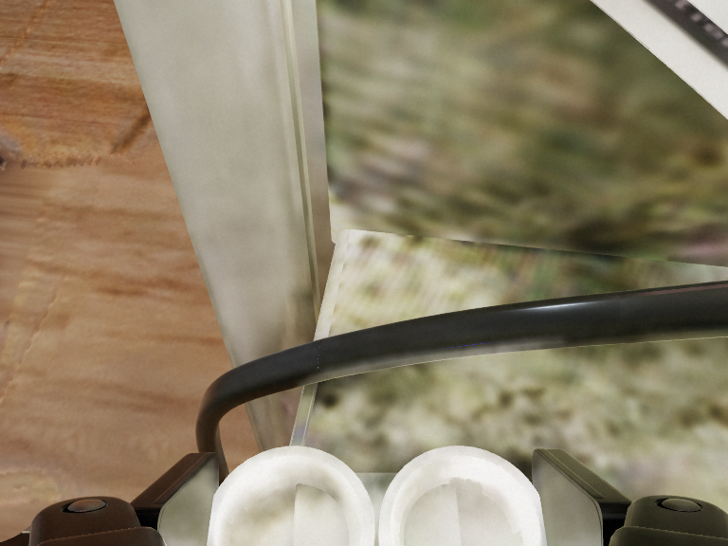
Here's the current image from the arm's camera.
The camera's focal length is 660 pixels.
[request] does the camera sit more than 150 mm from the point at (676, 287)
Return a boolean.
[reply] False
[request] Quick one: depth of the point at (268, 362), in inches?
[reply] About 5.7 in
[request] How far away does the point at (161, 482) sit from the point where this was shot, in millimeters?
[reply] About 103 mm
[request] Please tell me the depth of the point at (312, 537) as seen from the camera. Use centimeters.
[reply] About 12.4 cm
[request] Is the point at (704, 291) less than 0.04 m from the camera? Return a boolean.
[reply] False
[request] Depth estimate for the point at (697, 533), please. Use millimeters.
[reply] About 72 mm
